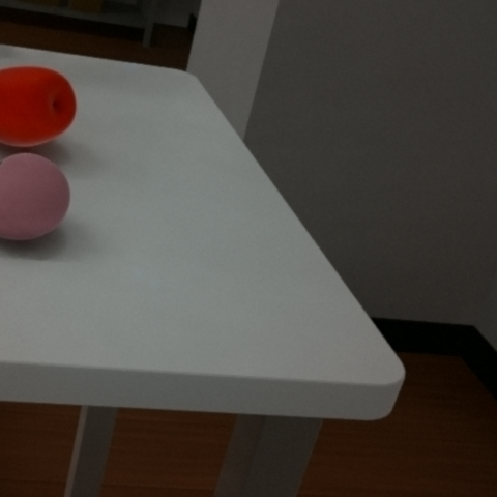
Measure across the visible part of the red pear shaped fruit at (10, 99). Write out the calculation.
Actual size: about 5.8 cm
Endpoints: (10, 67), (10, 144)
Apparent size = 144 - 67 = 77 px
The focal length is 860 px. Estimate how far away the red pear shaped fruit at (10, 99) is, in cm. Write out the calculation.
Distance from the camera = focal length * actual size / apparent size = 860 * 5.8 / 77 = 64.8 cm
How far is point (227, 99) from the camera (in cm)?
182.6
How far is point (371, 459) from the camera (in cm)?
162.4
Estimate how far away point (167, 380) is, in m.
0.446
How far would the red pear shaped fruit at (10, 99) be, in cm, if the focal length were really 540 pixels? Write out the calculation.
Distance from the camera = focal length * actual size / apparent size = 540 * 5.8 / 77 = 40.7 cm
